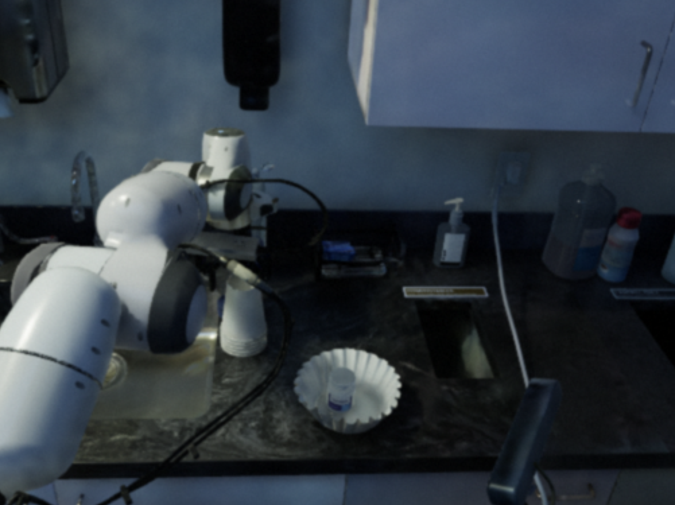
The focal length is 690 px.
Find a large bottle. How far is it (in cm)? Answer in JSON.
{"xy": [586, 204], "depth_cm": 147.5}
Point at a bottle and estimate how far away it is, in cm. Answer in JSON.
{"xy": [628, 234], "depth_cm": 150.7}
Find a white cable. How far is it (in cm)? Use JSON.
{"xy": [512, 175], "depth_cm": 155.8}
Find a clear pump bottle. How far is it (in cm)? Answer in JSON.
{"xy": [453, 229], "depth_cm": 153.0}
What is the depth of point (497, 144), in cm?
154.2
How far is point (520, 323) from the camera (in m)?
1.43
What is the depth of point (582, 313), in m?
1.47
